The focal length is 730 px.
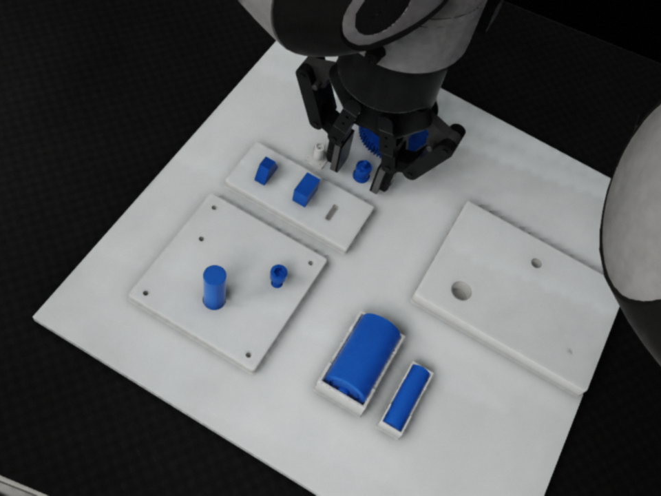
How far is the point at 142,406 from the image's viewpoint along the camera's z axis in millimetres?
519

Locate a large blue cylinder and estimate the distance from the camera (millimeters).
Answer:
(364,364), 516 millimeters

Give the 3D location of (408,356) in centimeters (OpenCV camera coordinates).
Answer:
(6.0, 8.3, 55.9)

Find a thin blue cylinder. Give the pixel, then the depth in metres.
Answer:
(403, 397), 0.527 metres

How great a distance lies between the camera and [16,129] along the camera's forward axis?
0.612 m

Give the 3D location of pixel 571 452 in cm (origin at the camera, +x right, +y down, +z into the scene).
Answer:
(18.2, 15.4, 54.8)

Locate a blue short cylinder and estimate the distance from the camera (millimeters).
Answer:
[213,297], 528 millimeters

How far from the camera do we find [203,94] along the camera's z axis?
659 millimetres

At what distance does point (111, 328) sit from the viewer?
536 mm

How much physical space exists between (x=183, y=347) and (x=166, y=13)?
1.120ft

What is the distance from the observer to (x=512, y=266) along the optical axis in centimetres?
59.5

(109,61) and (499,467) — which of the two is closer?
(499,467)

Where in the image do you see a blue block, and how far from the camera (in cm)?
[310,184], 59.2 cm

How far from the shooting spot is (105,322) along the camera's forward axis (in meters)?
0.538

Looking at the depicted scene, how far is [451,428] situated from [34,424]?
29.4 cm

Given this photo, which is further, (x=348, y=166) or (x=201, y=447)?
(x=348, y=166)

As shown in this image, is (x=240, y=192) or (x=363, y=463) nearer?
(x=363, y=463)

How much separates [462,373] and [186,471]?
0.215 m

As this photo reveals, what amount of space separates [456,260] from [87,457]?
0.312 m

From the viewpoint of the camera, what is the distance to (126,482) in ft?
1.617

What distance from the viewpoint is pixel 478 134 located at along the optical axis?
2.210ft
